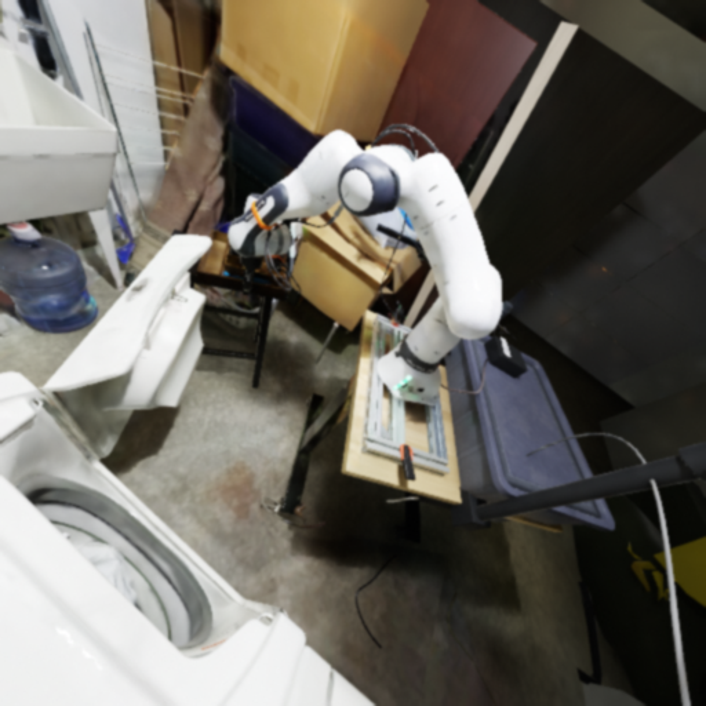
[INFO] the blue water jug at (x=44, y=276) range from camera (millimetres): 1041
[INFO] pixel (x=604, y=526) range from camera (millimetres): 658
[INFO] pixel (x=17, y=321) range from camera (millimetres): 1228
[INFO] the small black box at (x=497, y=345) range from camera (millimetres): 911
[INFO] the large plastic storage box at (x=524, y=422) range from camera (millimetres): 794
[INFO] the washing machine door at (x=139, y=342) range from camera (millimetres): 521
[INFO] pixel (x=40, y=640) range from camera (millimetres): 281
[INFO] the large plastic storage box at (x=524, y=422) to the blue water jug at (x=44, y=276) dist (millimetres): 1834
